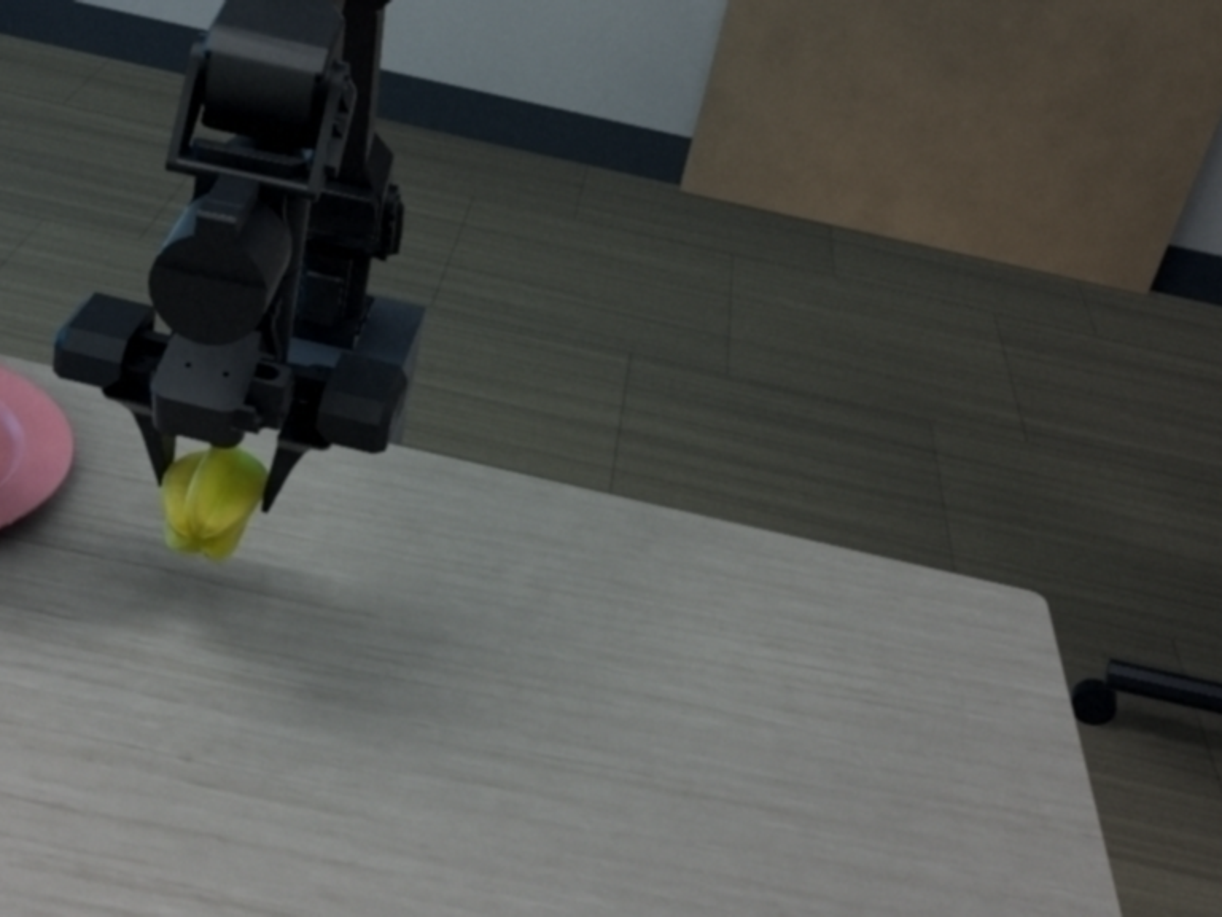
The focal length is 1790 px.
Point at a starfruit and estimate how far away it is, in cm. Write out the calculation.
Location: (199, 522)
Edges: (162, 486), (252, 510)
Size in the image = sqrt((252 - 162)^2 + (510 - 486)^2) = 93 px
Actual size: about 5.4 cm
Depth = focal length * actual size / size in the image = 1790 * 5.4 / 93 = 103.9 cm
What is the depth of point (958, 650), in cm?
116.5
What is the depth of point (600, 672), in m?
1.076
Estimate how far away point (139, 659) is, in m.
1.010
